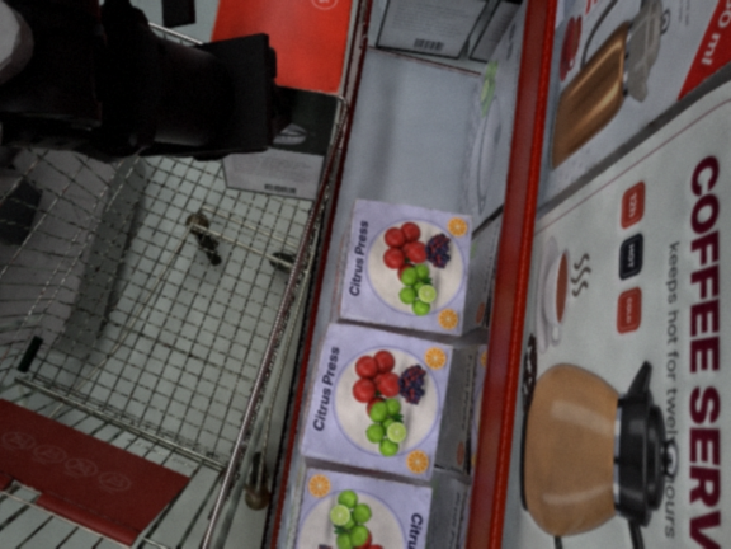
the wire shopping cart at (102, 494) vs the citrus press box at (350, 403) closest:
The citrus press box
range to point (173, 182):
148.6 cm
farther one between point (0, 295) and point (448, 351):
Point (0, 295)
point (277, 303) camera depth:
145.7 cm
